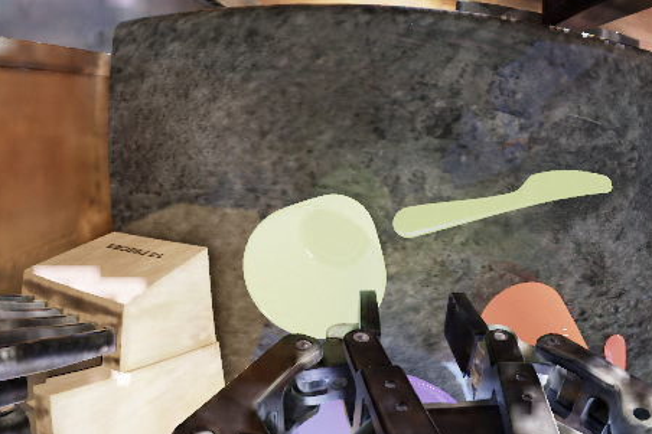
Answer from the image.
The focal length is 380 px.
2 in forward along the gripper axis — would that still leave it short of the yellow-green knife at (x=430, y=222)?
yes
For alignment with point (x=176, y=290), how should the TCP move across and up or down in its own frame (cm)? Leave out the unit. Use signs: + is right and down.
(-14.6, 2.8)
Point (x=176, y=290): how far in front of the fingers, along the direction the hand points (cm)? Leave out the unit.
7.1
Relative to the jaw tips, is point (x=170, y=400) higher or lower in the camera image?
lower
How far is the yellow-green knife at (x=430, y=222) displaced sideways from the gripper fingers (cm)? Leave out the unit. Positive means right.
3.0
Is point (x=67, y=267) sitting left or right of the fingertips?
left
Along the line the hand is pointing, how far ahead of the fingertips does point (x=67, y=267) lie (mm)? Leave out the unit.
46
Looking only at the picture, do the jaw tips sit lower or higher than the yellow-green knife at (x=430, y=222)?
lower
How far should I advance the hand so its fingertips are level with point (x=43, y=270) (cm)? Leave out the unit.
3.4
